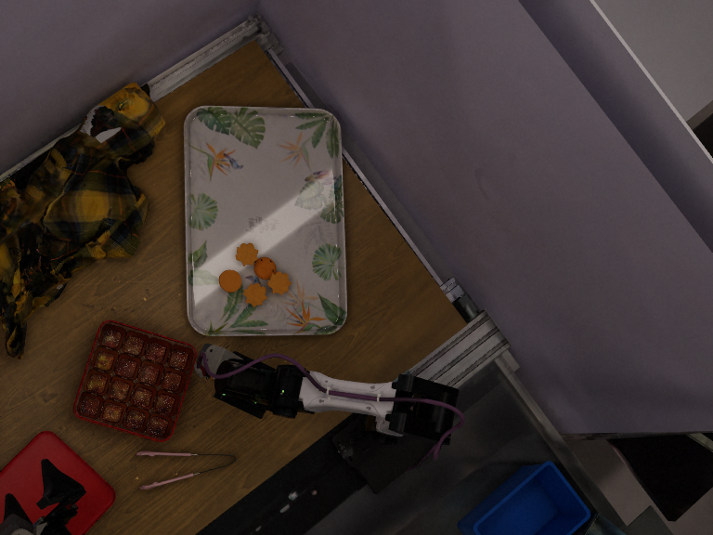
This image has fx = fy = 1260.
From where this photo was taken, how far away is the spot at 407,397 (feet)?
6.5 feet
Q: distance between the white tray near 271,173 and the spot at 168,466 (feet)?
1.9 feet
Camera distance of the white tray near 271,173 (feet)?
8.0 feet
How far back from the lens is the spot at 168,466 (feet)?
7.6 feet
